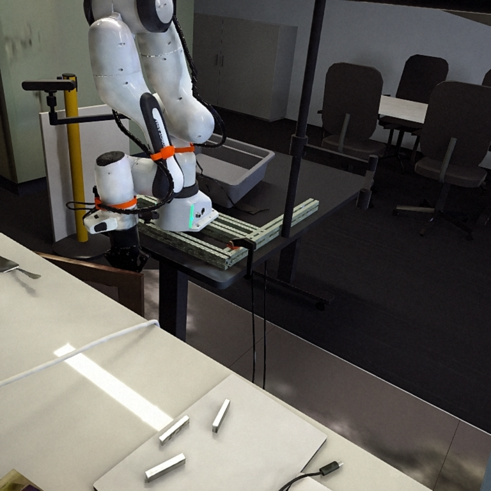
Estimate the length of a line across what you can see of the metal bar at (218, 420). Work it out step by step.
Actual size: about 5.8 cm
Opposite edges: (213, 432), (229, 400)
Size in the image = sqrt((229 - 213)^2 + (432 - 400)^2) = 36 px
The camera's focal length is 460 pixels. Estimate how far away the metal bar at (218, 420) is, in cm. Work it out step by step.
Depth = focal length * actual size / size in the image = 460 * 5.8 / 36 = 74.1 cm
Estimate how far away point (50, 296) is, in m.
0.989
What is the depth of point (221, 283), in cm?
127.0
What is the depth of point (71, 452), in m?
0.668
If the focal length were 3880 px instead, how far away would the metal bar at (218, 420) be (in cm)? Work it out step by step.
Depth = focal length * actual size / size in the image = 3880 * 5.8 / 36 = 625.1 cm
